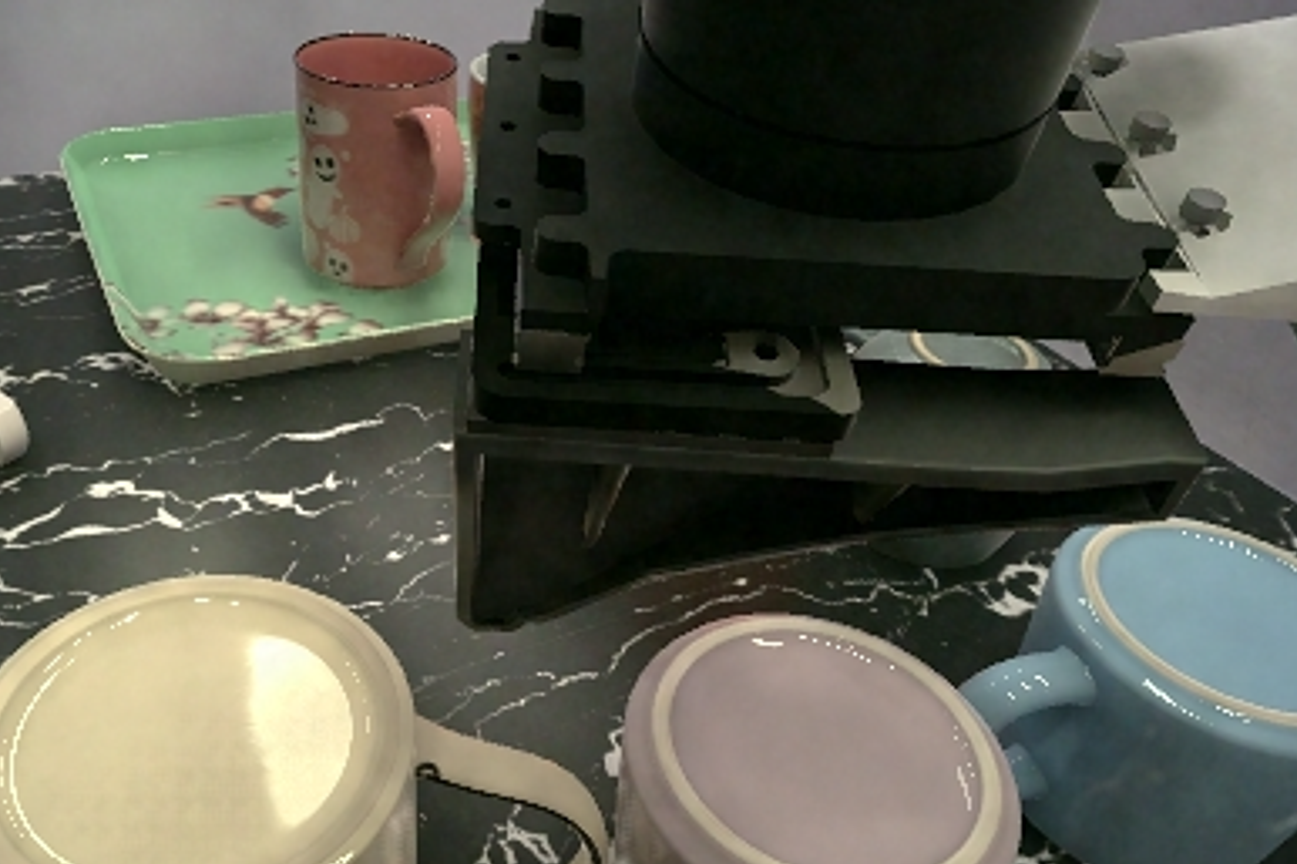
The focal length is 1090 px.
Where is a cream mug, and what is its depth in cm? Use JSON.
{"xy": [169, 711], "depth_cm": 25.5}
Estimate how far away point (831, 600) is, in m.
0.46
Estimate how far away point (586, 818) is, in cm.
27.7
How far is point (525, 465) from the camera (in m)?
0.18
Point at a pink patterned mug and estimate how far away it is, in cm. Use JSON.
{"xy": [408, 129], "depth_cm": 56.1}
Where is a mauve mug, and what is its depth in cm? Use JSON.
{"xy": [838, 835], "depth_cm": 26.9}
